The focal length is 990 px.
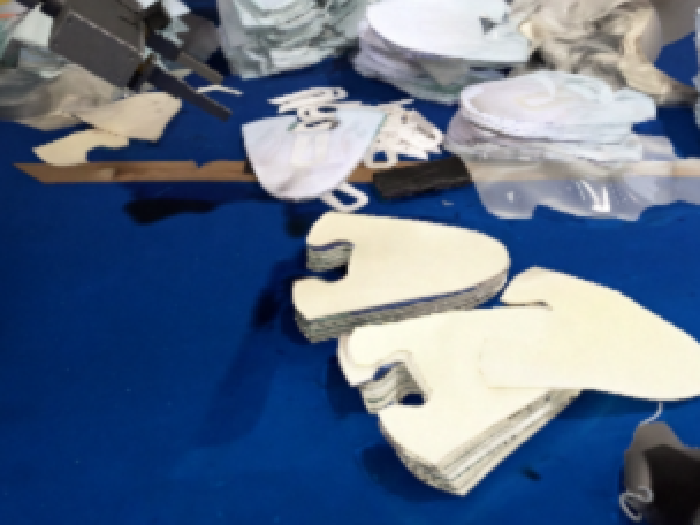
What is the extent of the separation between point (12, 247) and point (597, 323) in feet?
3.33

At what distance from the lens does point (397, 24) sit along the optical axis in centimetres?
205.0

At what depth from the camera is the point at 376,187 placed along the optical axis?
5.989 feet

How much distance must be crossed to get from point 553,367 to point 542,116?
67.4 cm

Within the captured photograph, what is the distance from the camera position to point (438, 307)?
147.4 cm

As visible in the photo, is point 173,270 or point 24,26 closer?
point 173,270

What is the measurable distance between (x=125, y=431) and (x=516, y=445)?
52.0 cm

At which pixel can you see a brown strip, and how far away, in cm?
[164,169], 195.8 cm

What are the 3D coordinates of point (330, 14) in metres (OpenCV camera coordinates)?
(-0.040, -0.561, 2.283)

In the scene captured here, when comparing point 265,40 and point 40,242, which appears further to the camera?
point 265,40

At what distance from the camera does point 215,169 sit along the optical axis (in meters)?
1.94

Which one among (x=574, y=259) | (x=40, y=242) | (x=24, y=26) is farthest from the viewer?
(x=24, y=26)

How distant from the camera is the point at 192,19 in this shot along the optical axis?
260.7 cm

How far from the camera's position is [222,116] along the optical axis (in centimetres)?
107.3

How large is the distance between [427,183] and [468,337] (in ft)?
1.60

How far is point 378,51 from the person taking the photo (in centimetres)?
217.7

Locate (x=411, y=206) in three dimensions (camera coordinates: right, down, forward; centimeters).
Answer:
(11.0, -10.0, 176.0)

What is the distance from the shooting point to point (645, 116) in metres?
1.81
